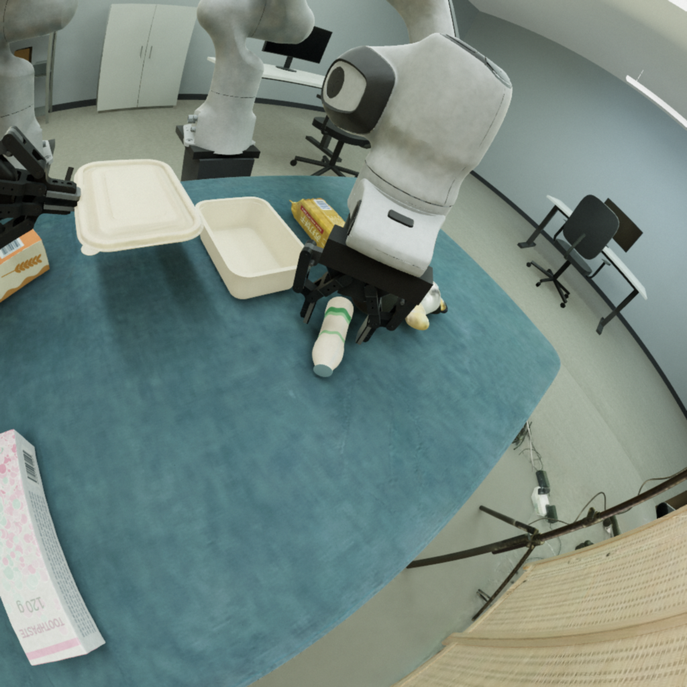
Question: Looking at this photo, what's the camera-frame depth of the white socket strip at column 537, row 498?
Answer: 1315 millimeters from the camera.

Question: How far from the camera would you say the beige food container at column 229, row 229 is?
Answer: The depth is 501 millimeters.

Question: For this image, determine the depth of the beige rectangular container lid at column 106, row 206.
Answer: Depth: 250 millimeters.

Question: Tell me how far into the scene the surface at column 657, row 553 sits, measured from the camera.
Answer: 507 millimeters.

